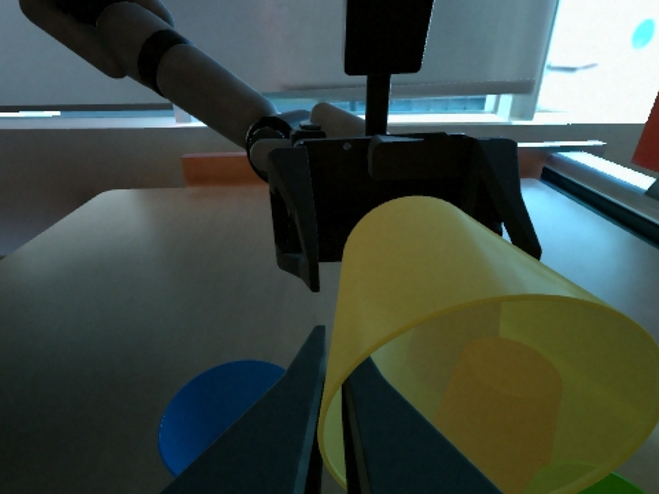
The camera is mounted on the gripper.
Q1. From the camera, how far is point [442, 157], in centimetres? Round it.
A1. 20 cm from the camera.

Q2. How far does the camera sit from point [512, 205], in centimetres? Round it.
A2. Depth: 15 cm.

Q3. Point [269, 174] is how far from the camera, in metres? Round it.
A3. I'd say 0.19 m.

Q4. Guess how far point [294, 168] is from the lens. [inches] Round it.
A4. 7 in from the camera.

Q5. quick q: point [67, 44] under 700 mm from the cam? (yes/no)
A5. Yes

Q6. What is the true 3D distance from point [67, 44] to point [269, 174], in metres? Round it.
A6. They're about 0.34 m apart.

